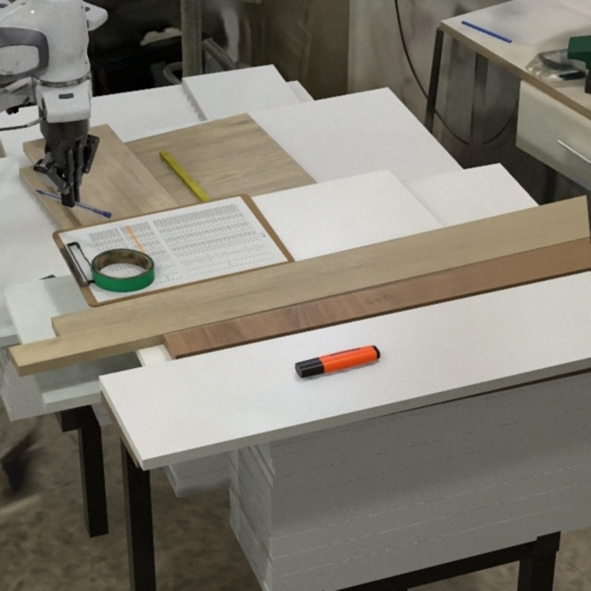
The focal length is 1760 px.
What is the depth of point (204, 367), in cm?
239.9
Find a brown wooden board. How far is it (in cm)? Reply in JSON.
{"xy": [372, 300], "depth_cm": 252.7}
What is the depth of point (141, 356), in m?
2.453
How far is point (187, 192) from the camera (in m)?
3.089
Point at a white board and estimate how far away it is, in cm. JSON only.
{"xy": [155, 423], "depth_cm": 229.6}
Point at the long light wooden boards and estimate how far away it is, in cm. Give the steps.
Position in the image: (74, 336)
Opposite edges: (8, 353), (588, 220)
Size in the image = sqrt((588 - 8)**2 + (353 - 220)**2) = 595 px
Actual size ~ 91.4 cm
Depth = focal length * actual size / size in the image = 1760 * 91.4 / 595 = 270.4 cm
